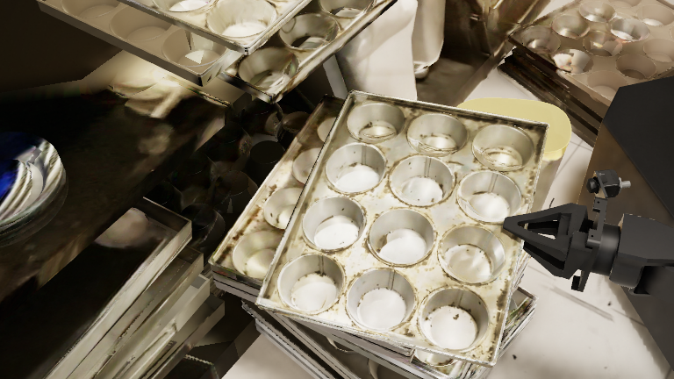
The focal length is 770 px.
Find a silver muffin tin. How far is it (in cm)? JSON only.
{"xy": [369, 265], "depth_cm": 86.1}
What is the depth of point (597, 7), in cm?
161.6
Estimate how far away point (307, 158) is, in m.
1.087
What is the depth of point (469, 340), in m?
0.824
